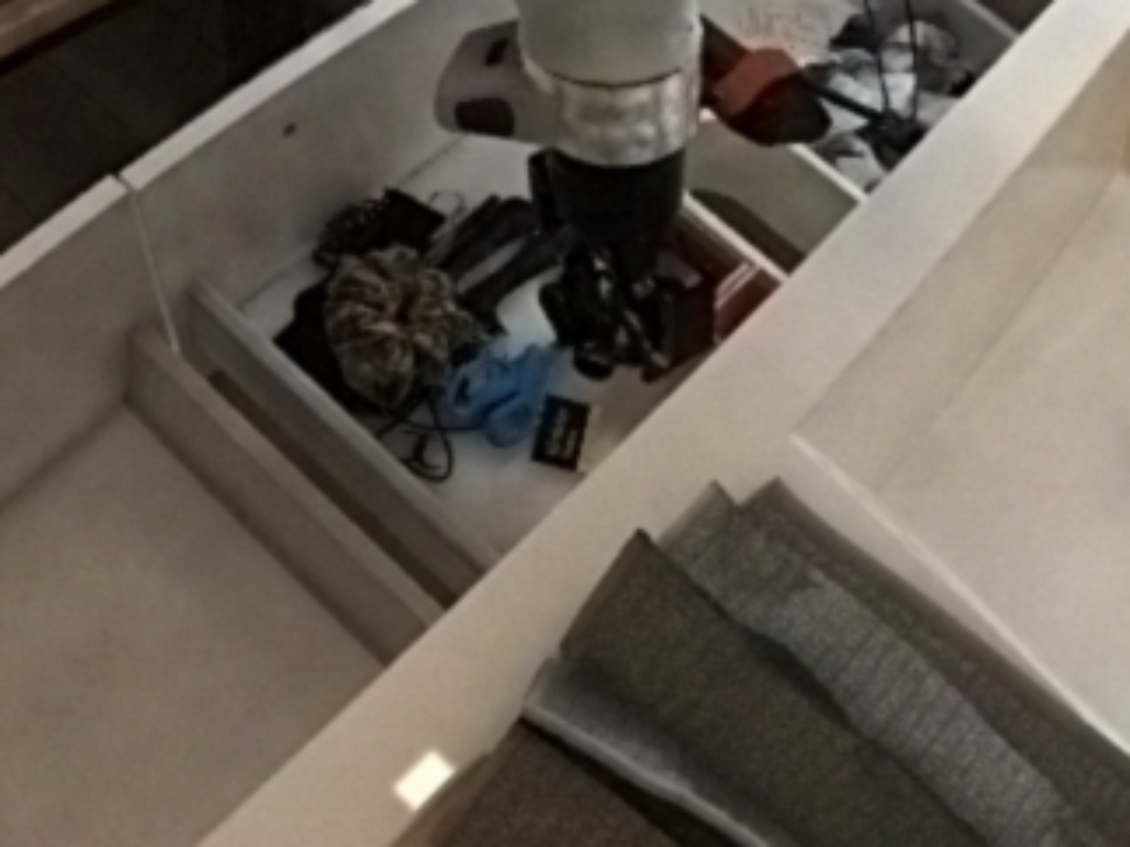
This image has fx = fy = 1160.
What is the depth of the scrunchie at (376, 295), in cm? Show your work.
Actual span: about 9.2 cm
Edge pixels: (365, 256), (423, 380)
Span in pixels = sqrt((423 - 365)^2 + (380 - 256)^2) = 137 px
Distance = focal length * actual span / span in pixels = 1160 * 9.2 / 137 = 77.9 cm
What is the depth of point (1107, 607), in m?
0.605
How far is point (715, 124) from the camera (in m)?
0.816
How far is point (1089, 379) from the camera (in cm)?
66.6
